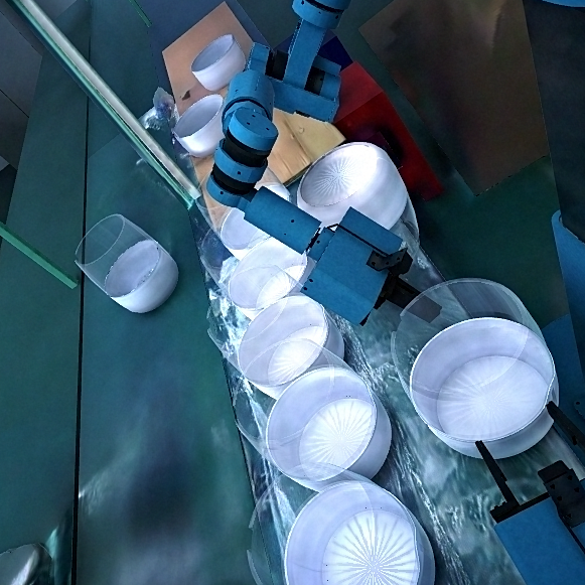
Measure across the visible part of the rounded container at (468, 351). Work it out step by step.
Physical size ≈ 20.8 cm
Edges: (435, 285), (518, 452)
Apparent size = √((518 − 435)² + (452 − 285)²) = 186 px
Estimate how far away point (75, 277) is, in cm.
145.0
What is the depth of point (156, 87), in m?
1.95
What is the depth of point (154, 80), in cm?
200.7
